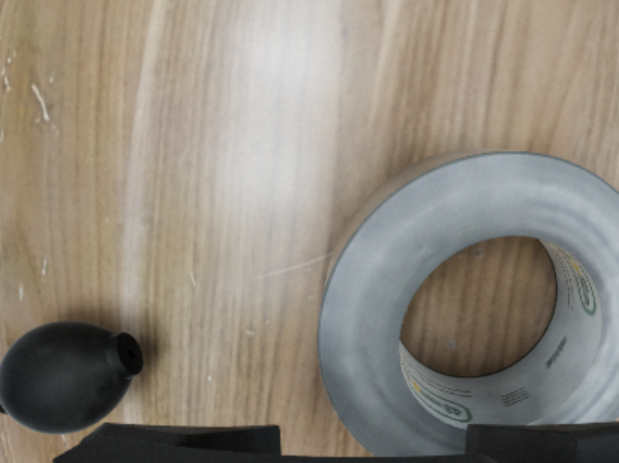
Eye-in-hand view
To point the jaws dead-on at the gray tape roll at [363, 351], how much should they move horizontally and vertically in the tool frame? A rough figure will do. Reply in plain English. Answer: Move the gripper 0 cm to the left and 2 cm up.
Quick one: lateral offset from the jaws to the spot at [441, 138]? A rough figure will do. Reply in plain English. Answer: Roughly 3 cm to the right for the spot at [441, 138].
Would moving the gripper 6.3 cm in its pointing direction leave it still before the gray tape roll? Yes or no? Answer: no
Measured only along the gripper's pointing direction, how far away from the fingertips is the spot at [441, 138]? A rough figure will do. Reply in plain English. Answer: Close to 7 cm.
